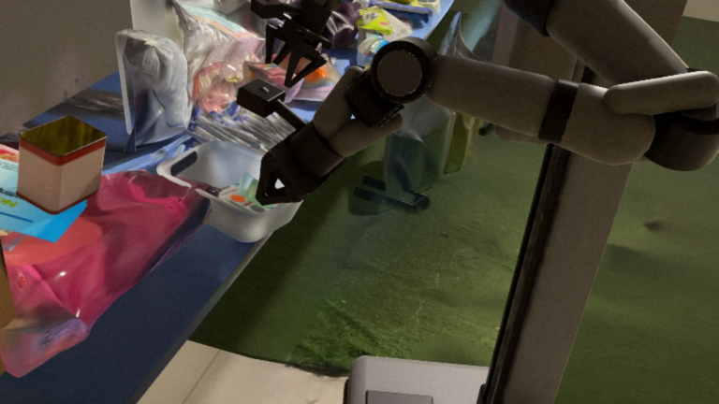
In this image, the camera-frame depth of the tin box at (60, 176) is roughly 37.9 in.
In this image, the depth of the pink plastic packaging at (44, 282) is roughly 34.9 in.
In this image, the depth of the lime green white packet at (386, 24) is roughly 72.1 in.
